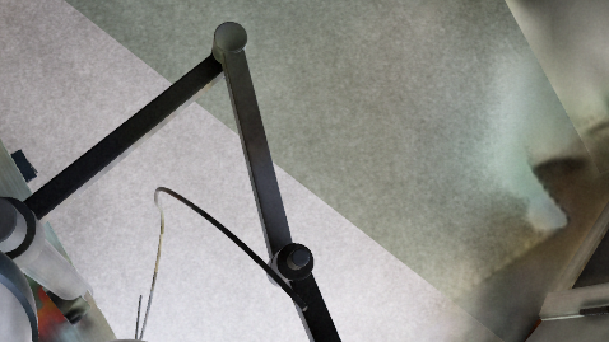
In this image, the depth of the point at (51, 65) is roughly 172 centimeters.
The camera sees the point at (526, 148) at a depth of 186 centimeters.
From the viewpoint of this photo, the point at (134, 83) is 174 centimeters away.
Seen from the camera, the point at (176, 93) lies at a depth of 69 centimeters.
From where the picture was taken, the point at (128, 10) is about 178 centimeters away.
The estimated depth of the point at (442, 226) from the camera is 178 centimeters.
